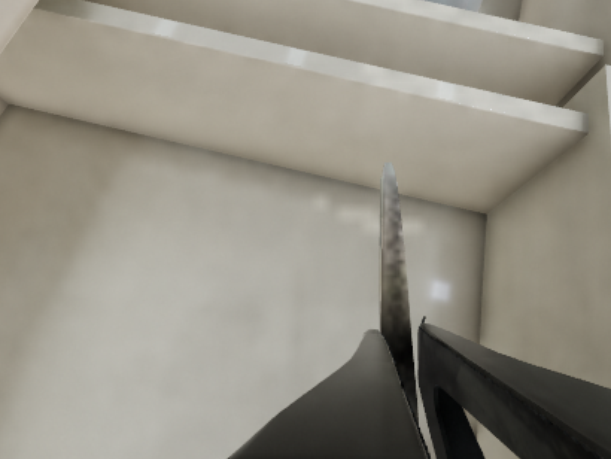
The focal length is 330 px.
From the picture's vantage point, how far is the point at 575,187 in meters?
0.127

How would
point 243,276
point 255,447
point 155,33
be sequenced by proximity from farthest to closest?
point 243,276 → point 155,33 → point 255,447

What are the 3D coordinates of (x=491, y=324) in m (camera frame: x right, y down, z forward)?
(0.111, 0.055, 0.182)

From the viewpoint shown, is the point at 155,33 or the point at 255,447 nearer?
the point at 255,447

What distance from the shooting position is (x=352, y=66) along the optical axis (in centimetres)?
14.3

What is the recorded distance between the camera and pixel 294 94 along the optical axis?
0.162 m

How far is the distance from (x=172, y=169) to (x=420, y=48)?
0.586ft

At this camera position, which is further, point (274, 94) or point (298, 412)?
point (274, 94)

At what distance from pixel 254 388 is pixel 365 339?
0.456 ft

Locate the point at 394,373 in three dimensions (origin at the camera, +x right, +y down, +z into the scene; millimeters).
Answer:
(15, 23, 52)

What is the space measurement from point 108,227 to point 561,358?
258mm

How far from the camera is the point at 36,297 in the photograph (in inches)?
8.87

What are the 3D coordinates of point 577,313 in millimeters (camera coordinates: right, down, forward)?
(105, 32, 114)

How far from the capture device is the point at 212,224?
9.09 inches

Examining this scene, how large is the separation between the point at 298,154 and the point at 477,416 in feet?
0.607

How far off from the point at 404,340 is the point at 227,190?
0.174 m

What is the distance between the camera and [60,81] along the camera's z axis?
219mm

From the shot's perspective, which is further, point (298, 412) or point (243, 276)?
point (243, 276)

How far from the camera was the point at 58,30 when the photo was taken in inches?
6.81

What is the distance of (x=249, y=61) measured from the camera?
5.94 inches

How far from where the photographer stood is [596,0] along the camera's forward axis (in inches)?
5.93

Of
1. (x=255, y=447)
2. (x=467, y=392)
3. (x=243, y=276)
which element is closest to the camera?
(x=255, y=447)

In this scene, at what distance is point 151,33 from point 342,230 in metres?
0.143
